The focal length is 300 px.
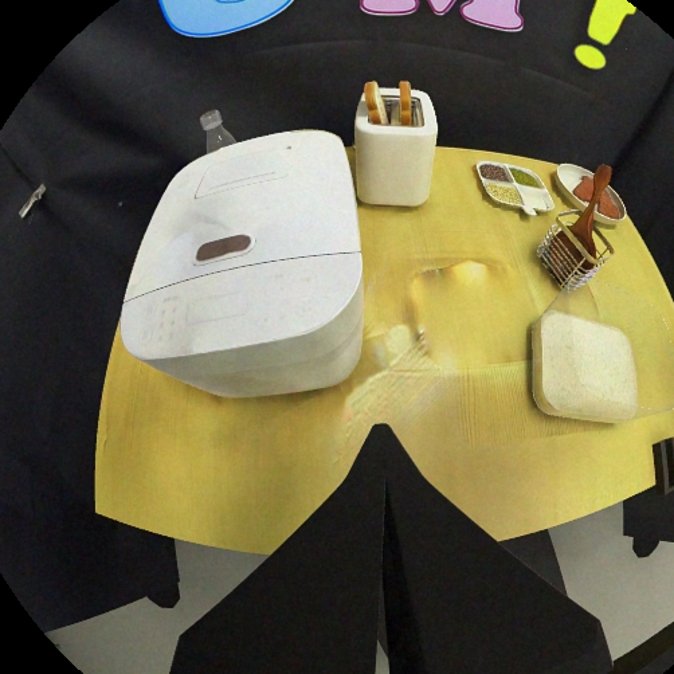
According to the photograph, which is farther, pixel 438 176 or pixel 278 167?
pixel 438 176

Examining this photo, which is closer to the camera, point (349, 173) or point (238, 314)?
point (238, 314)

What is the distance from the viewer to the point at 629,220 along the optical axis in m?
0.45

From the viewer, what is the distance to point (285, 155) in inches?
11.39

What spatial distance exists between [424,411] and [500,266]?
26.8 cm

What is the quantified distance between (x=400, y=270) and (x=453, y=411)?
220 mm

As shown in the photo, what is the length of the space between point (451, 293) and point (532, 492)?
0.30 m

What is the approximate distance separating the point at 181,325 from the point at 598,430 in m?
0.52

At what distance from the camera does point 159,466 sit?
13.93 inches

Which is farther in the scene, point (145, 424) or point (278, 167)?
point (145, 424)

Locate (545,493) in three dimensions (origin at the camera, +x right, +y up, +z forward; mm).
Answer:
(261, -199, 275)

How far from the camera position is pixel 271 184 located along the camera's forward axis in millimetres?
263

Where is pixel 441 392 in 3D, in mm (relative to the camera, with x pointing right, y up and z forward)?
(129, -69, 352)

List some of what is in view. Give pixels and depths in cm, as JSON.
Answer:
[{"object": "white rice cooker", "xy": [263, 309], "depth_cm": 20.8}, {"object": "white round plate", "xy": [569, 180], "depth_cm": 50.3}, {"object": "silver wire utensil holder", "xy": [541, 257], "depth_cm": 41.0}, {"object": "white divided dish", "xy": [541, 203], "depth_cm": 47.4}]

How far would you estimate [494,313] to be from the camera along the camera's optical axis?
1.271 ft

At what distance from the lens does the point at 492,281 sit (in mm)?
410

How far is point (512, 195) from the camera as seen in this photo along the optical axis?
468 millimetres

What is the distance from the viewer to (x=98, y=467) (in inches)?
14.20
